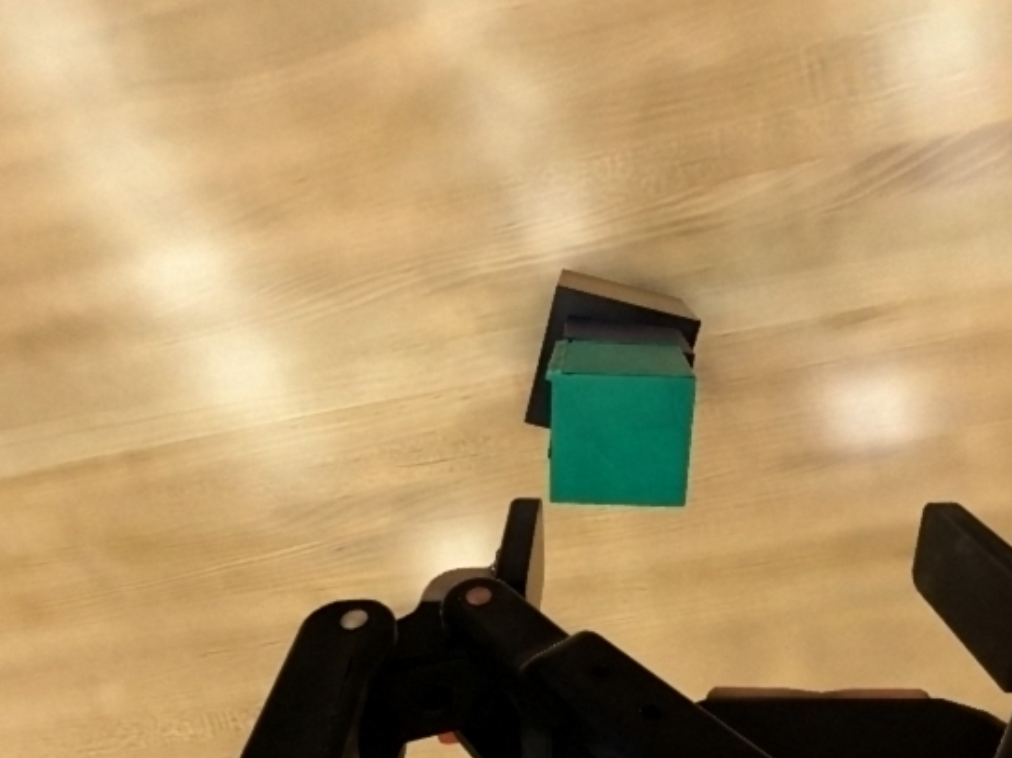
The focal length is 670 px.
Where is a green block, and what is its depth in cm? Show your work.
Position in the image: (602, 459)
Endpoints: (551, 421), (691, 425)
Span in pixels = sqrt((691 - 551)^2 + (425 - 421)^2) = 140 px
Real span ≈ 4.3 cm
Depth = focal length * real span / span in pixels = 670 * 4.3 / 140 = 20.6 cm
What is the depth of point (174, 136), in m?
0.340
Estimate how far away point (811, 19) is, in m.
0.316
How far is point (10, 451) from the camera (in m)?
0.396
